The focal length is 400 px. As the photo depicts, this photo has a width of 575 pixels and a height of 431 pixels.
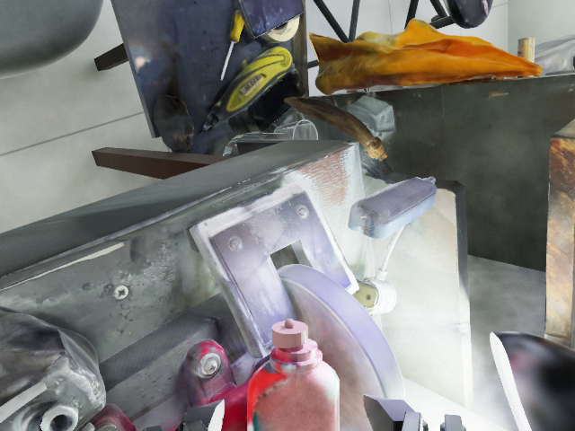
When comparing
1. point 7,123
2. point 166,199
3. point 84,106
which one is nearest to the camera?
point 166,199

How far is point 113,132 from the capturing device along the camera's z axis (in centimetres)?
106.6

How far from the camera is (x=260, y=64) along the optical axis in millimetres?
772

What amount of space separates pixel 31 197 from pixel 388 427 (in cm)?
104.9

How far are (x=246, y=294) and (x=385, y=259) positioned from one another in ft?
0.597

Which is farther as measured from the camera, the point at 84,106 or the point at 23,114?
the point at 84,106

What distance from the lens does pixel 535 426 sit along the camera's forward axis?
0.851 feet

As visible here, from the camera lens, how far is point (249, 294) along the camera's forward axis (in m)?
0.271

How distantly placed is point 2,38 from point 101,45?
378 mm

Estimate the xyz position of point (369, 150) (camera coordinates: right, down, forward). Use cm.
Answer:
(7.9, -6.3, 38.2)

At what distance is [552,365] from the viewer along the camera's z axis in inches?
11.09

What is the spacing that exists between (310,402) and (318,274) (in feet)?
0.274

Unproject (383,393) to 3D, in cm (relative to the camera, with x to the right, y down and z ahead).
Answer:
(6.0, 11.2, 24.8)

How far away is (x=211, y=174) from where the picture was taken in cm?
38.5

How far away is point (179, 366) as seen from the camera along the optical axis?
26.7cm

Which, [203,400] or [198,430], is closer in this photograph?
[198,430]

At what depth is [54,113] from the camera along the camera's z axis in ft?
3.182

